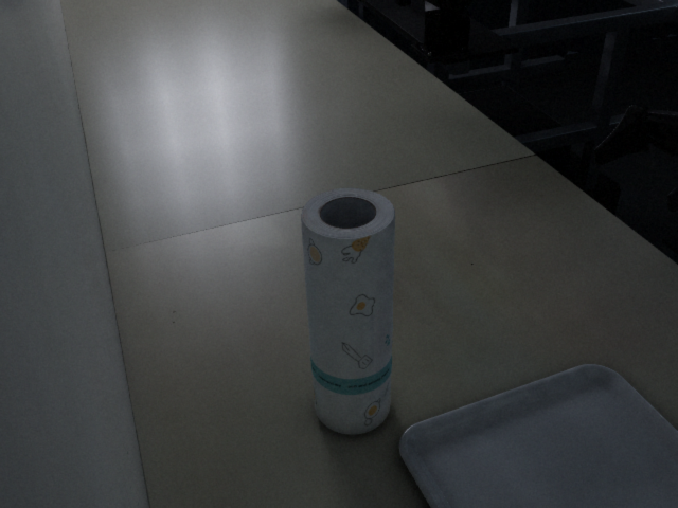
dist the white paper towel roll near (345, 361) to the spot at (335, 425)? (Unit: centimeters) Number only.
9.7
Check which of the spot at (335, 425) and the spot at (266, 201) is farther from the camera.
spot at (266, 201)
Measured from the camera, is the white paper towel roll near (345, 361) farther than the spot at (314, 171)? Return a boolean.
false
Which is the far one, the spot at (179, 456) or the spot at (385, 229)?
spot at (179, 456)
